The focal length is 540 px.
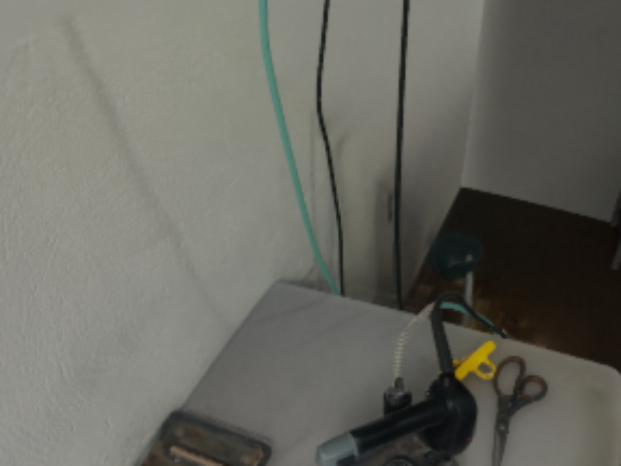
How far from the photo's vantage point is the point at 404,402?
1.821 ft

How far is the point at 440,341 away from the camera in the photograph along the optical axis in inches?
21.63

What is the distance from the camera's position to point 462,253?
2180 millimetres

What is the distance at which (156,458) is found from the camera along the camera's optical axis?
2.077 feet

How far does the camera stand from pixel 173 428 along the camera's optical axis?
67.3 cm

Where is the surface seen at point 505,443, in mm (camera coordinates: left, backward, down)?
(-247, -612, 266)

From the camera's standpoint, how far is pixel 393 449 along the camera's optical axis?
554 millimetres

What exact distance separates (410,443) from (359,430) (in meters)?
0.090

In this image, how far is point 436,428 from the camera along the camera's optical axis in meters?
0.536

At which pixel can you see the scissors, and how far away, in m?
[520, 385], 0.688 m

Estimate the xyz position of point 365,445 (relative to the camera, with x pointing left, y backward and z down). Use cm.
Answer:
(-5.1, -49.9, 20.9)

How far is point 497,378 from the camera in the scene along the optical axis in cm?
70.0
